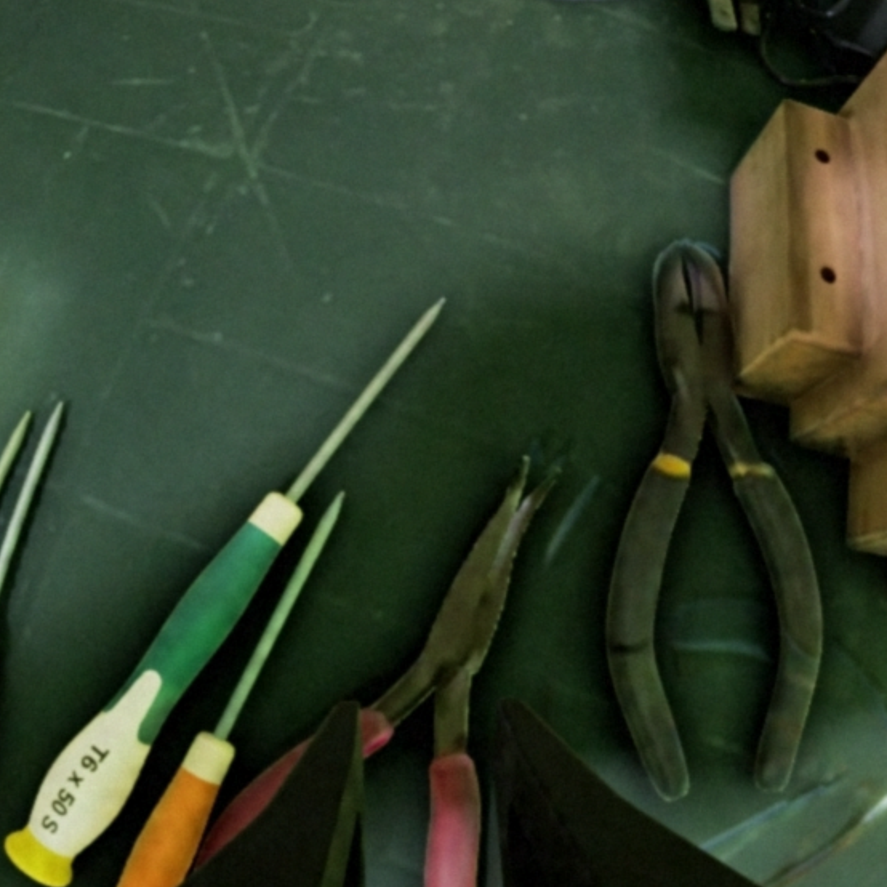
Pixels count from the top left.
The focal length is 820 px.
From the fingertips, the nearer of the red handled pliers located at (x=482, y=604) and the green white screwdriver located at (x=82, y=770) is the red handled pliers.
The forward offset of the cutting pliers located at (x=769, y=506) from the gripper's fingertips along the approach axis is 47 millimeters.
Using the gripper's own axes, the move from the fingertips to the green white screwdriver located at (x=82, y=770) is 60 millimeters left, 22 millimeters down and 14 millimeters forward.
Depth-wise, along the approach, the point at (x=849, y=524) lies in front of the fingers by 50 millimeters.
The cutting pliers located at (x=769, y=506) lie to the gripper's right.
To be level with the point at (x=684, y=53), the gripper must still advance 126 millimeters.
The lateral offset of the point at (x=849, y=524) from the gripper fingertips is 92 millimeters right.
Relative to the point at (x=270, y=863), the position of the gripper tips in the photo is higher.
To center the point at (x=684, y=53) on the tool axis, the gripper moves 71 millimeters right and 101 millimeters up.
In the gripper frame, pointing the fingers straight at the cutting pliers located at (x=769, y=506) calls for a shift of 69 millimeters right and 11 millimeters up.
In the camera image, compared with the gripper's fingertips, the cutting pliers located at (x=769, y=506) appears higher.
